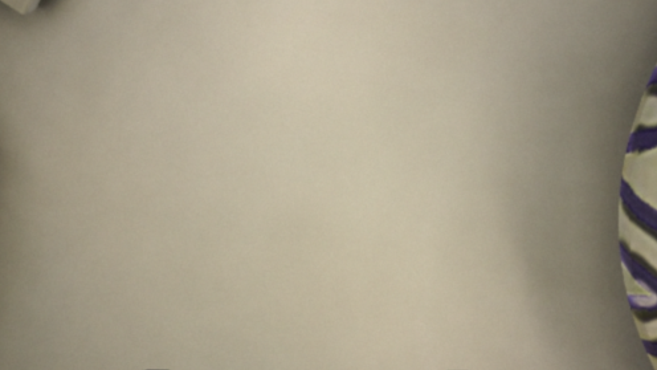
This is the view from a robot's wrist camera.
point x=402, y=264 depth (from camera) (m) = 0.248
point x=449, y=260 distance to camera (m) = 0.243
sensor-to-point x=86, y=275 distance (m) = 0.280
